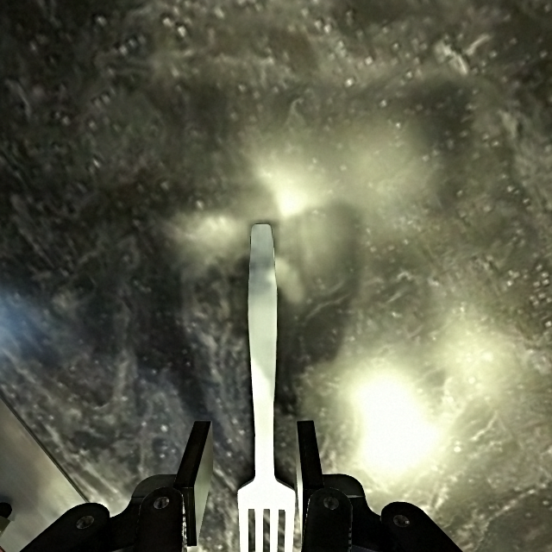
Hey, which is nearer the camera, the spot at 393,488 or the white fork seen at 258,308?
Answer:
That would be the white fork seen at 258,308.
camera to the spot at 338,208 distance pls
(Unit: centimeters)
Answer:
Maybe 15.0 centimeters.
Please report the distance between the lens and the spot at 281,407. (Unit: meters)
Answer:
Maybe 0.171 meters.
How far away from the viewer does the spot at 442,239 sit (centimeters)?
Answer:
15.2 centimeters, roughly.
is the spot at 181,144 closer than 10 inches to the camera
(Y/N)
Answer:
Y
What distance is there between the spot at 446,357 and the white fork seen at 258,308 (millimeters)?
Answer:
That's roughly 79 millimeters.
